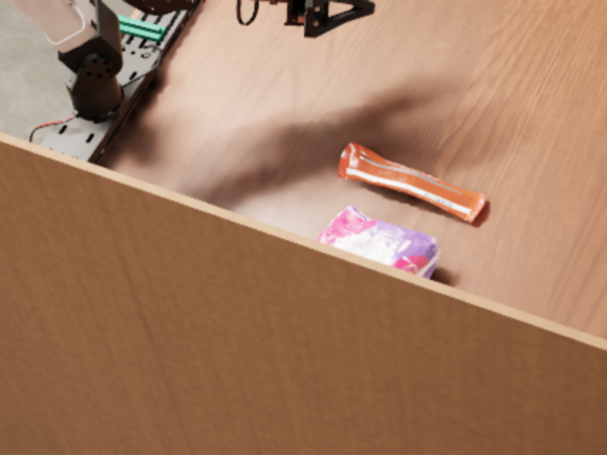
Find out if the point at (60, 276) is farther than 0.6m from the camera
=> Yes.
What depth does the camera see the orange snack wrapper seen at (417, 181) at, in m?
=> 1.64m.
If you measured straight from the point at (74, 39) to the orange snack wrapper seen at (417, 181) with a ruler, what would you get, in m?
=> 0.44m.
